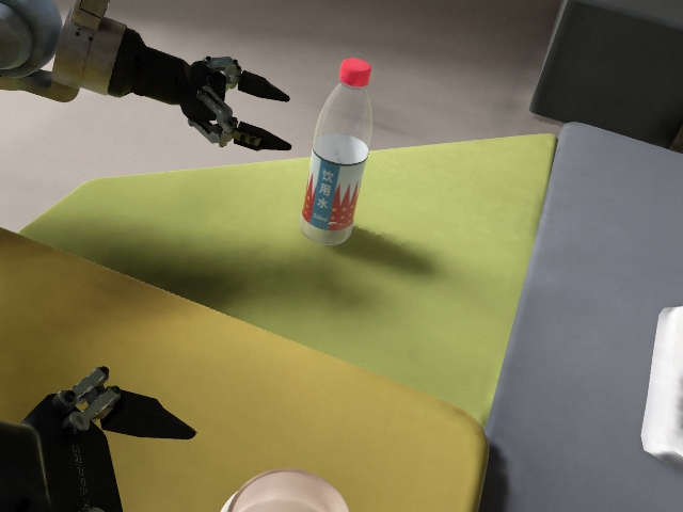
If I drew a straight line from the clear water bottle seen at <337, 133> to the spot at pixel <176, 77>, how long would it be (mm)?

About 176 millimeters.

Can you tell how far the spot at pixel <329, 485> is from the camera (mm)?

About 448 millimeters.

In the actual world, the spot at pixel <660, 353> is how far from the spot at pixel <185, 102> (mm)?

About 594 millimeters.

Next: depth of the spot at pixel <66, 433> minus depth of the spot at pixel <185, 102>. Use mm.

About -380 millimeters.

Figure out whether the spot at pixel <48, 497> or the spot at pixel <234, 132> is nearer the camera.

The spot at pixel <48, 497>.

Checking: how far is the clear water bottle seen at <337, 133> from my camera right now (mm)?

About 750 millimeters.

